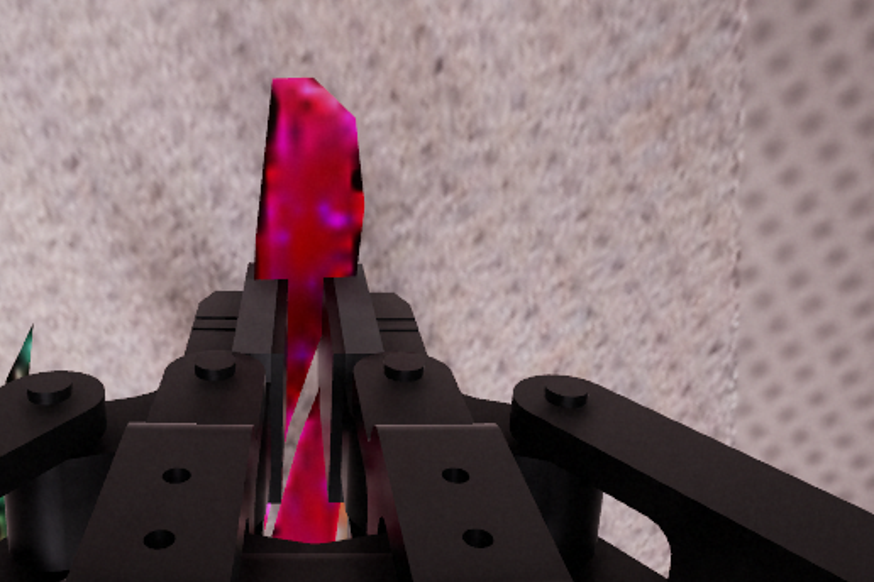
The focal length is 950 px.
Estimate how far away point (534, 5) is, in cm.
19.6
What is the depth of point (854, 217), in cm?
21.5
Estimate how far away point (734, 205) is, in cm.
21.3
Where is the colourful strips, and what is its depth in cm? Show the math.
Pixel: (300, 173)
Edges: (254, 254), (357, 265)
Size in the image = √((357 − 254)² + (265 − 254)²) = 104 px
Actual size ≈ 1.6 cm
Depth = focal length × actual size / size in the image = 950 × 1.6 / 104 = 14.6 cm
